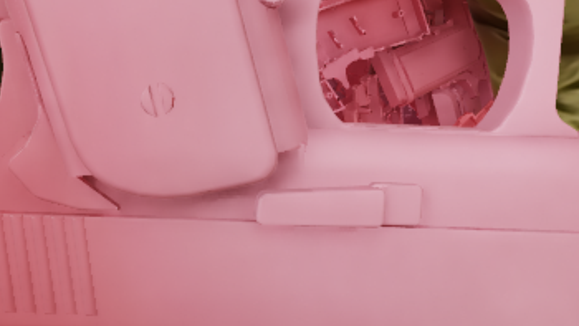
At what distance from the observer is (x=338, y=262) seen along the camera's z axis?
0.08 metres

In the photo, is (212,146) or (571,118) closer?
(212,146)

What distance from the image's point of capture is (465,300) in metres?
0.09

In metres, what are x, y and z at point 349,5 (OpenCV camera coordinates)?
(0.042, -0.113, 0.400)

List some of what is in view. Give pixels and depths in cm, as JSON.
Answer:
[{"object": "pink toy gun", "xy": [230, 163], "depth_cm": 7.4}]

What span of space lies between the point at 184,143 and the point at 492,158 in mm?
47

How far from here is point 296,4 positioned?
0.09m

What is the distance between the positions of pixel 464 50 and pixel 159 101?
0.41 m

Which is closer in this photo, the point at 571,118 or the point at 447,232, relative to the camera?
the point at 447,232

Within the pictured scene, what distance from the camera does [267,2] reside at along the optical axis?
78 millimetres

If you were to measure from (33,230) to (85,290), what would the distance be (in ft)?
0.04

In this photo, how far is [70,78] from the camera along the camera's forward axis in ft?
0.23

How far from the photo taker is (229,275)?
82 mm

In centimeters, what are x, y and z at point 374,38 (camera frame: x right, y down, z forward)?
(6.0, -9.1, 41.0)

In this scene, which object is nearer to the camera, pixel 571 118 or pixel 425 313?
pixel 425 313

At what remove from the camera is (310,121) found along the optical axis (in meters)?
0.09

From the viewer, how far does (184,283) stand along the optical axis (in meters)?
0.08

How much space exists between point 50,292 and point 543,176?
75 mm
